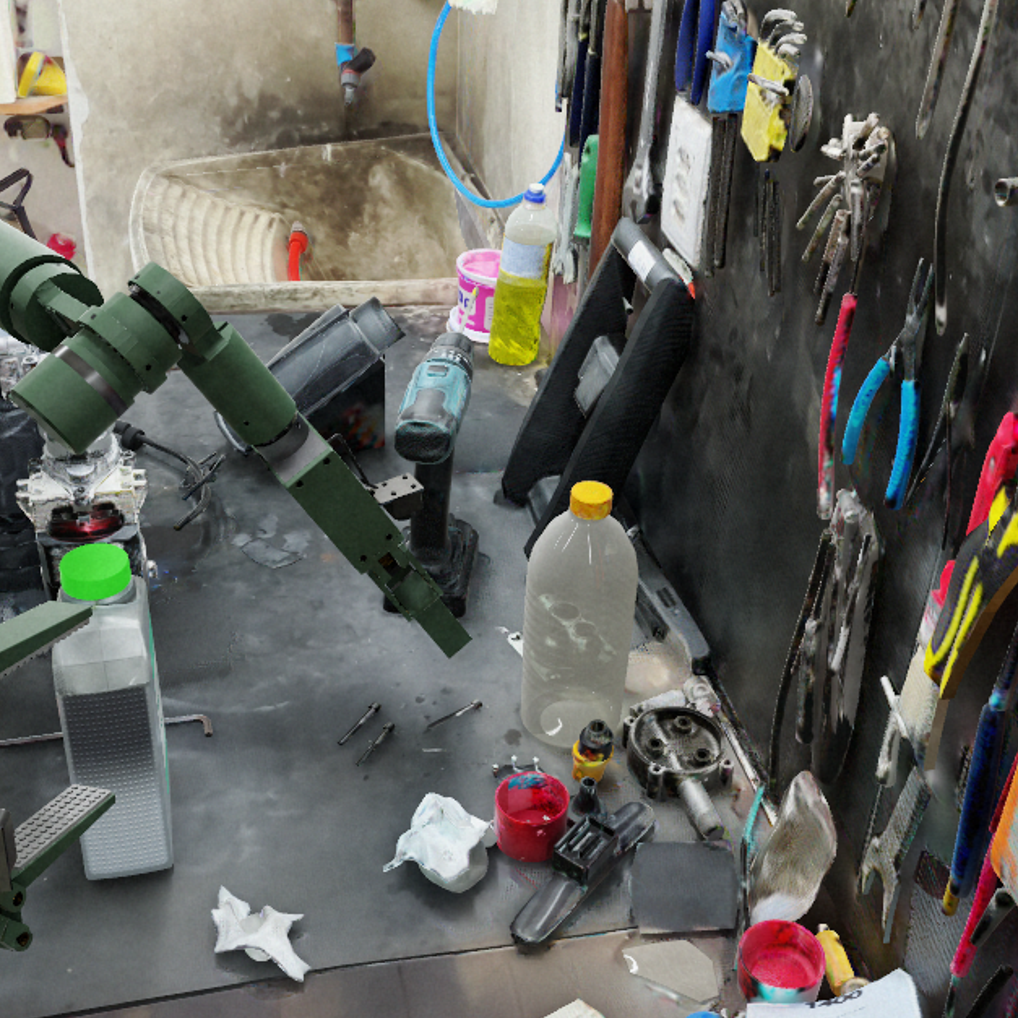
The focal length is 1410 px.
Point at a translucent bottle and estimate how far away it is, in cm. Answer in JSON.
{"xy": [578, 577], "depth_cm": 99.6}
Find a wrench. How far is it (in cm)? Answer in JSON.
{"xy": [647, 195], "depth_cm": 120.6}
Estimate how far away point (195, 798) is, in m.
1.02
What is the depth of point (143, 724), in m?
0.89
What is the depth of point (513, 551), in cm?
130.5
